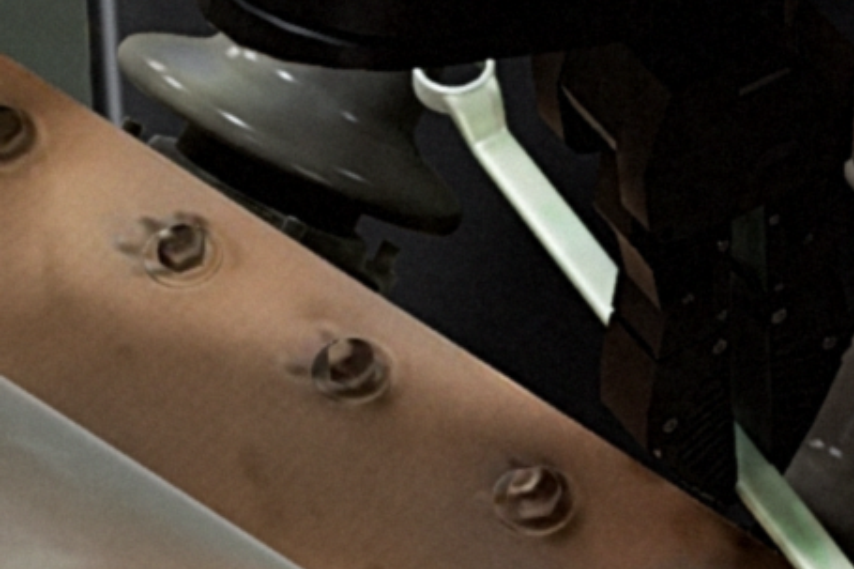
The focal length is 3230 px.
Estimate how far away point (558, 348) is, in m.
1.451
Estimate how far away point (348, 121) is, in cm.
107.7
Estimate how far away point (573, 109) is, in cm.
84.2
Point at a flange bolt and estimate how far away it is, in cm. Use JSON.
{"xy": [342, 361], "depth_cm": 98.4}
